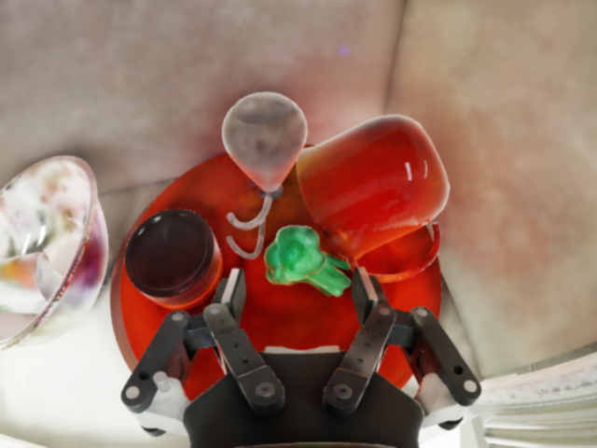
Which is closest to the camera between the small red pot at (x=189, y=303) and the spot at pixel (x=421, y=245)? Format: JSON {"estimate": "small red pot at (x=189, y=303)"}
Looking at this photo, what's the depth of the black lid at (x=177, y=268)? (Unit: metres) Format: JSON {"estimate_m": 0.172}
please estimate depth for the spot at pixel (x=386, y=306)
(Unit: metres) Format: JSON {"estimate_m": 0.136}
